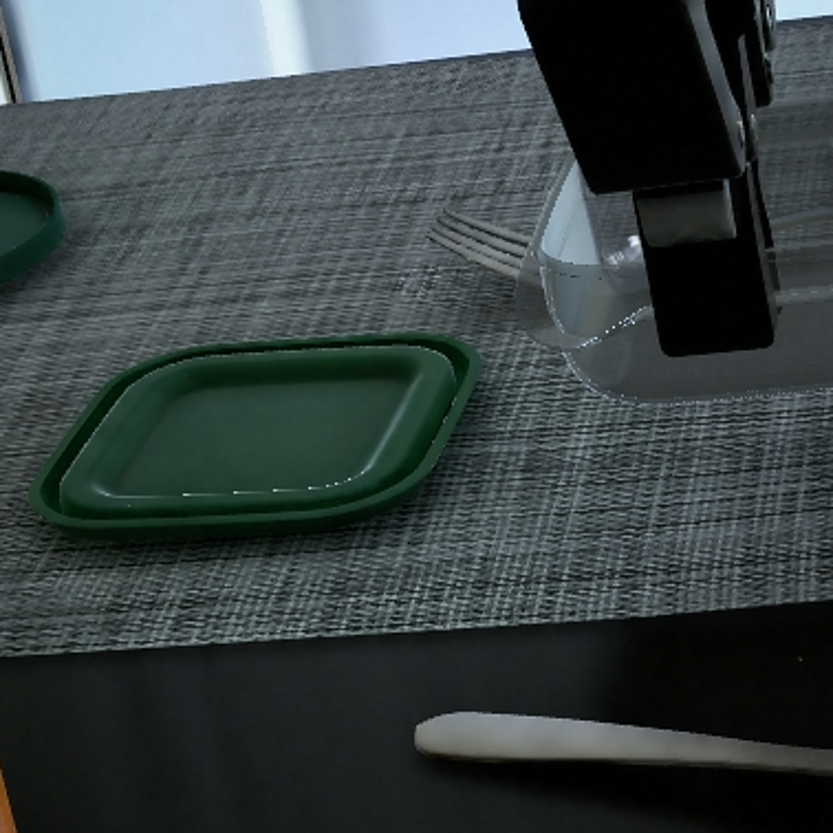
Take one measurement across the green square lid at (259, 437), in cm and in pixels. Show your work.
Actual size ~ 9.0 cm
Edges: (55, 449), (453, 427)
Size in pixels = sqrt((453 - 55)**2 + (449 - 427)**2) = 399 px
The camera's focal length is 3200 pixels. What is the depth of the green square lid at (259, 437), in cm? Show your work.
Depth = focal length * actual size / size in pixels = 3200 * 9.0 / 399 = 72.2 cm
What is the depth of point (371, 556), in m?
0.645
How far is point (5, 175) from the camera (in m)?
0.864
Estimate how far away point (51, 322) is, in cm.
78.3
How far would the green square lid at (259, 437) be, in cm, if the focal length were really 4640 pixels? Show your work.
Depth = focal length * actual size / size in pixels = 4640 * 9.0 / 399 = 104.7 cm
